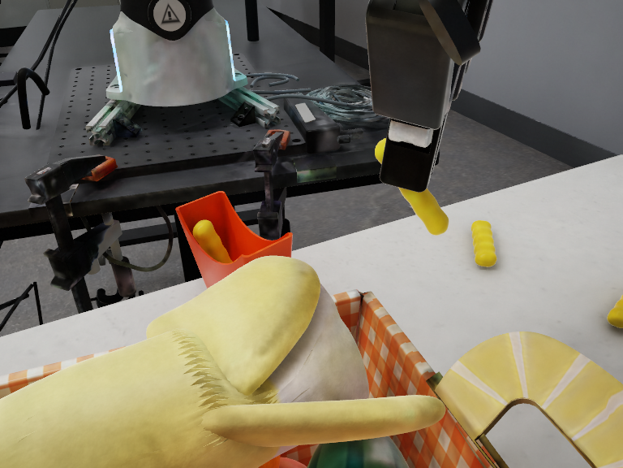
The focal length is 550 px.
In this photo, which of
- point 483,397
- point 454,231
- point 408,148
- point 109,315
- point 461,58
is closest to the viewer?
point 461,58

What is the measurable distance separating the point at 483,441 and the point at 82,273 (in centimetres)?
55.1

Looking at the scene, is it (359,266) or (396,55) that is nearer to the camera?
(396,55)

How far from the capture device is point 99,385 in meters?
0.13

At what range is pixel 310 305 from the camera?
0.16 m

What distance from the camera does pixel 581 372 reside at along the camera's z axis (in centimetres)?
16.3

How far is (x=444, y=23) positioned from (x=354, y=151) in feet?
2.09

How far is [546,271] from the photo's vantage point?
1.306 ft

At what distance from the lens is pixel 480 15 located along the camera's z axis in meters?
0.20

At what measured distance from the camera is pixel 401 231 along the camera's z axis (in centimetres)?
44.7

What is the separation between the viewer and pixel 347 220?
2141 mm

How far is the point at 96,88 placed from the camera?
87.9 centimetres

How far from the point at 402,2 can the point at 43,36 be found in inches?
52.02

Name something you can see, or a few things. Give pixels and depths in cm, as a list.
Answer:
- yellow toy fry (438,225): 26.6 cm

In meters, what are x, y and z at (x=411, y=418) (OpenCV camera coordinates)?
(0.024, 0.044, 0.132)

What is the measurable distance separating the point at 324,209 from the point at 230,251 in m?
1.84

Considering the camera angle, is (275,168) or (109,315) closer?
(109,315)

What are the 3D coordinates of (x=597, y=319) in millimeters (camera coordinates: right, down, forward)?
(183, 55, 354)
